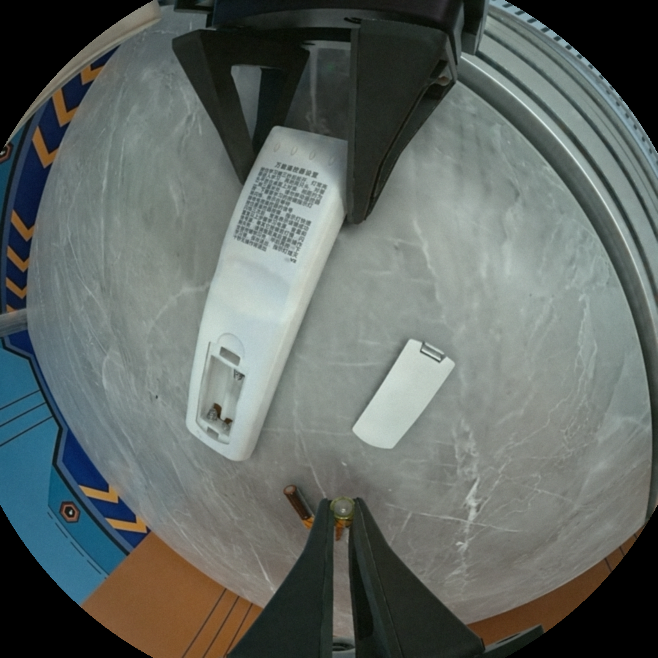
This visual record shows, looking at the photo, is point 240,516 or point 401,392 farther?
point 240,516

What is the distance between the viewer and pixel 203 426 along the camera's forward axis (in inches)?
5.35

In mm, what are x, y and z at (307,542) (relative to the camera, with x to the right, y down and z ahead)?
(-7, 69, 63)

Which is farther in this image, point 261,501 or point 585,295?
point 261,501

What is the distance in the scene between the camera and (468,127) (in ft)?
0.280

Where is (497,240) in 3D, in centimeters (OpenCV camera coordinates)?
(7.8, -4.1, 9.6)

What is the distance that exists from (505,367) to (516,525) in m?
0.155

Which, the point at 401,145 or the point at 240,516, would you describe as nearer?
the point at 401,145

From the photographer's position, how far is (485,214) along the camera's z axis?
9.5cm

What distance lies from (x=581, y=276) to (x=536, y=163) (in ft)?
0.207

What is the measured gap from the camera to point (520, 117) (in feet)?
0.270

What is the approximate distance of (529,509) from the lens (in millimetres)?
120

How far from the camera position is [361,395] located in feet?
0.421

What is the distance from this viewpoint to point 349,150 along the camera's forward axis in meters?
0.066

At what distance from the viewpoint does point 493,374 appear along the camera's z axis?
0.110 m

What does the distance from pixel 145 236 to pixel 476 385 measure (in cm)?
22.5

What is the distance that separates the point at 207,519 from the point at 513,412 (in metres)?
0.301
